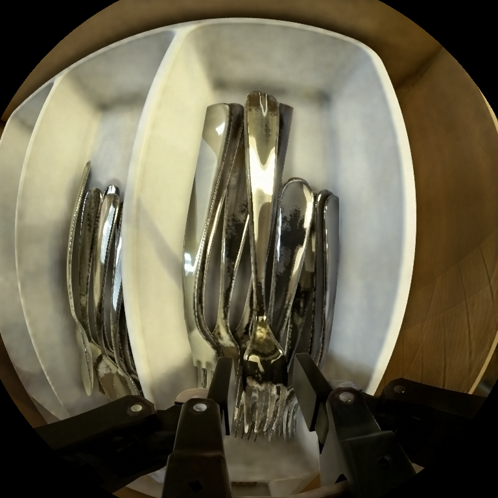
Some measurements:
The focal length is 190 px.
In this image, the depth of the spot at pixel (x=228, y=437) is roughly 0.101 meters.
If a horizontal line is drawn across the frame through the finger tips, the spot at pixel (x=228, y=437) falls below it.
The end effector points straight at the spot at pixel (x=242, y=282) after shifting 0.012 meters left and 0.046 meters up.
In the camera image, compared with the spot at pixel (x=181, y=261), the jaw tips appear lower.
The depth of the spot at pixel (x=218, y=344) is 0.094 meters.
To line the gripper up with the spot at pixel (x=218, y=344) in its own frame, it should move 0.024 meters left and 0.012 meters up.
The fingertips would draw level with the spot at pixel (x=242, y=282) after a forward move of 0.012 meters.
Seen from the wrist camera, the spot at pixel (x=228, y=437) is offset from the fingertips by 0.024 meters left.
